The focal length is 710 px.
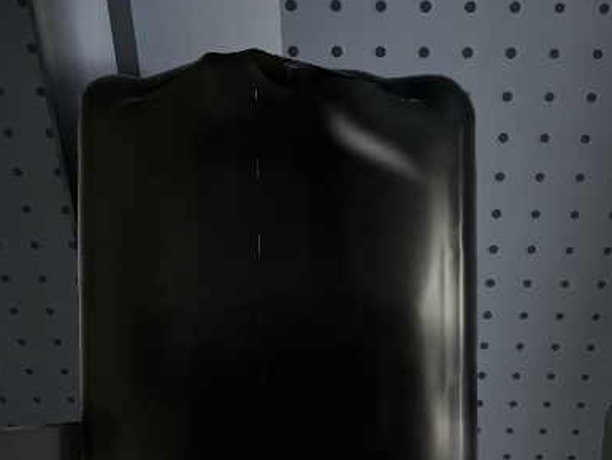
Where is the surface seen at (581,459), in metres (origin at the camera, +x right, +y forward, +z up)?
(0.212, 0.522, -0.177)

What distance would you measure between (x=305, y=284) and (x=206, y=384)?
2.0 centimetres

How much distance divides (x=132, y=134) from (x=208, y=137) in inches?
0.44

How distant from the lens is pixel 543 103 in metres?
0.422

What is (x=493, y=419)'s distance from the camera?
20.26 inches

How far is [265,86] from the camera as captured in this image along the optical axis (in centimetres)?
10.4

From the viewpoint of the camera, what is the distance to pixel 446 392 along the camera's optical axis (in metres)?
0.105

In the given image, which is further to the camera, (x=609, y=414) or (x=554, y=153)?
(x=554, y=153)

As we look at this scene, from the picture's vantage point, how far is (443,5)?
408 millimetres

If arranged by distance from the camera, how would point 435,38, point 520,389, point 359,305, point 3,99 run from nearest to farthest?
point 359,305
point 435,38
point 3,99
point 520,389

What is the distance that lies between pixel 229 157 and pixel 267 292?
0.065ft

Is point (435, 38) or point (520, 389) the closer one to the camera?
point (435, 38)

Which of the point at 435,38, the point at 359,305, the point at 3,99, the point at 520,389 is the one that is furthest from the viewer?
the point at 520,389

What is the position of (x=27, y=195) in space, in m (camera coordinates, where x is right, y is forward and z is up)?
(-0.176, 0.477, 0.021)

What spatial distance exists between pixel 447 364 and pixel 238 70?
52 millimetres

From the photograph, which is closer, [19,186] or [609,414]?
[609,414]

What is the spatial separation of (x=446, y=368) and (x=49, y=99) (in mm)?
87

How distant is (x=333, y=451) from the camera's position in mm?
102

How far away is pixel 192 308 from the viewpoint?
0.338 ft

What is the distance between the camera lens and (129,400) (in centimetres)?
10.4

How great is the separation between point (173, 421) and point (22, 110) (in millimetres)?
395

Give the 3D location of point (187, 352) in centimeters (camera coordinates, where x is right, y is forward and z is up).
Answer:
(-1.7, 10.3, -1.8)

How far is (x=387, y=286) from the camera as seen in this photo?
10.3cm
